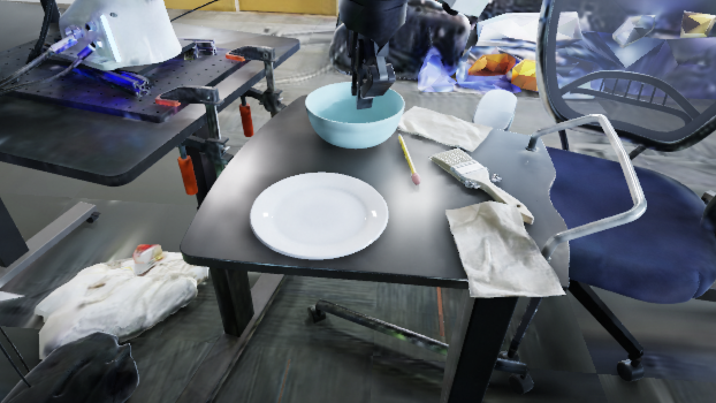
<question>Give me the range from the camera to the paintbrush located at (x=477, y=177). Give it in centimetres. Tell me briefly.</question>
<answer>Roughly 70.5 centimeters from the viewpoint.</answer>
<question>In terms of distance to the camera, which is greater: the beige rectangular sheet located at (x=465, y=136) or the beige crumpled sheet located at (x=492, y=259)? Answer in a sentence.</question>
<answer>The beige rectangular sheet is the farther one.</answer>
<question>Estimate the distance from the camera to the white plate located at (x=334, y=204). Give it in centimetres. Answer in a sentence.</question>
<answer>It's roughly 66.0 centimeters from the lens.</answer>
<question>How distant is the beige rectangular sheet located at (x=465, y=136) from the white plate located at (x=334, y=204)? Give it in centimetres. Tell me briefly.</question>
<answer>Just about 30.8 centimeters.</answer>
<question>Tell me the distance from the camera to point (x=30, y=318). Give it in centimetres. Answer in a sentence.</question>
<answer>I'd say 134.4 centimeters.</answer>
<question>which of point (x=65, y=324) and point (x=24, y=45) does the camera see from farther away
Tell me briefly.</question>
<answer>point (x=65, y=324)</answer>
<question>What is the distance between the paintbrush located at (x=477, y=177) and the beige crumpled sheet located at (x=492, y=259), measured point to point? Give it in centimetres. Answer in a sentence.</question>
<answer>I get 17.6 centimeters.</answer>
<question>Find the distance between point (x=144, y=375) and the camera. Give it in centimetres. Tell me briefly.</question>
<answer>120.5 centimeters.</answer>
